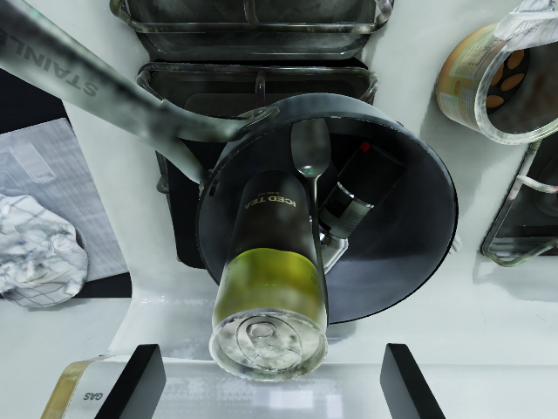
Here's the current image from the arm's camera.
> Compare the drink can at pixel (278,273) with the spot at (361,402): which one is closer to the camera?
1. the drink can at pixel (278,273)
2. the spot at (361,402)
1. the drink can at pixel (278,273)
> please estimate depth for the grate at pixel (121,15)
1. 20.3 centimeters
2. 11.7 centimeters
1. 20.3 centimeters
> Depth estimate for the spot at (408,316), please.
1. 76.9 centimeters
2. 35.3 centimeters
2. 35.3 centimeters
> How far off is the open can at pixel (456,92) from whoever took this picture?
1. 12.1 centimeters
2. 21.9 centimeters
2. 21.9 centimeters
> In terms of distance from the camera, does the spot at (510,67) exceed the spot at (540,21)?
1. Yes
2. No
1. Yes
> Need the farther of the spot at (49,171) and the spot at (157,95) from the camera.
1. the spot at (49,171)
2. the spot at (157,95)
1. the spot at (49,171)
